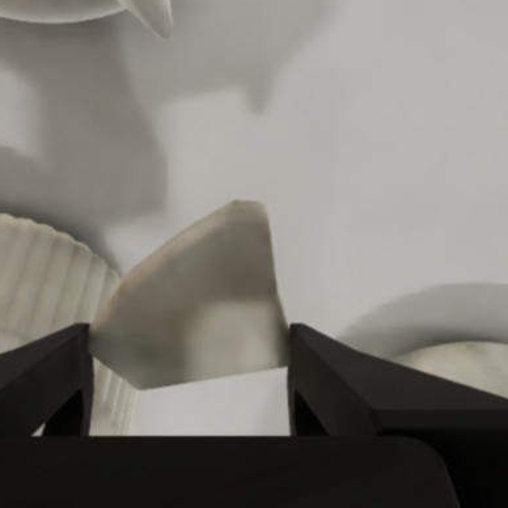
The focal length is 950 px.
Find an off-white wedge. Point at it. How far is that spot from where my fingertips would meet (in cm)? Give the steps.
Where the fingertips would meet: pixel (190, 354), depth: about 18.2 cm
Off-white wedge: pixel (198, 284), depth: about 16.6 cm
Forward = object depth - fingertip depth = 16.6 - 18.2 = -1.6 cm
Right of the fingertips: about 0.2 cm
Down from the fingertips: about -1.4 cm
Distance = sqrt(forward^2 + right^2 + down^2) = sqrt((-1.6)^2 + 0.2^2 + (-1.4)^2) = 2.1 cm
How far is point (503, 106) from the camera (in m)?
0.216
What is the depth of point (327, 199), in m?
0.229
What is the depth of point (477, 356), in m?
0.243
